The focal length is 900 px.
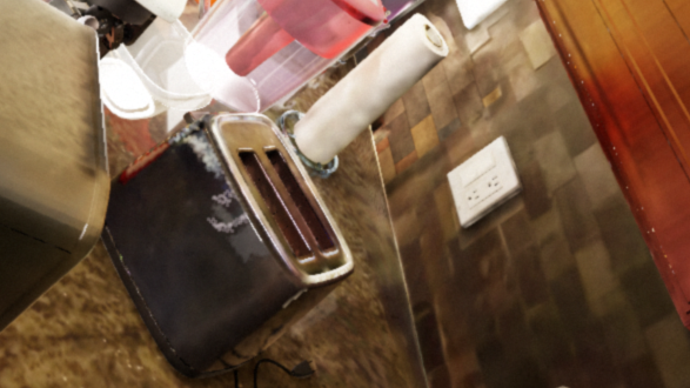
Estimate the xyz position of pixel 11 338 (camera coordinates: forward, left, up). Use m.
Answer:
(0.851, 0.312, -0.135)

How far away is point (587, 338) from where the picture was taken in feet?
3.92

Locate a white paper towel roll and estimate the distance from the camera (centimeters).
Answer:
[319, 140], 144.8 centimeters

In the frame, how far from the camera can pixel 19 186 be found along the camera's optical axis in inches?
17.74

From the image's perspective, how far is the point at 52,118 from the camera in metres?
0.49

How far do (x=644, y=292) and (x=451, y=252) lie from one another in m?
0.35

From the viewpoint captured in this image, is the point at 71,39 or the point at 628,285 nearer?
the point at 71,39

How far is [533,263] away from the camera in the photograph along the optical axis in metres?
1.31

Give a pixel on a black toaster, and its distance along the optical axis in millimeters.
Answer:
(202, 213), 943 millimeters

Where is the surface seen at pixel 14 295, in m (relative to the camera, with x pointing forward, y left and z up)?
(0.495, 0.180, -0.055)

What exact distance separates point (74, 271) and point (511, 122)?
0.78 metres

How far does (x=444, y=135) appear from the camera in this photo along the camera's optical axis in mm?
1565

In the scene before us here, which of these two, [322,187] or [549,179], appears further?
[322,187]

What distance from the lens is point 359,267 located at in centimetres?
140.1

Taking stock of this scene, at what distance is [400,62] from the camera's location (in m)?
1.35

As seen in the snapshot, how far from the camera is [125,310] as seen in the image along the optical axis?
979mm

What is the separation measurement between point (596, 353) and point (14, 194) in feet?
2.95

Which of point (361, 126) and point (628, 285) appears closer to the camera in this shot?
point (628, 285)

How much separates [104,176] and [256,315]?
0.47 m
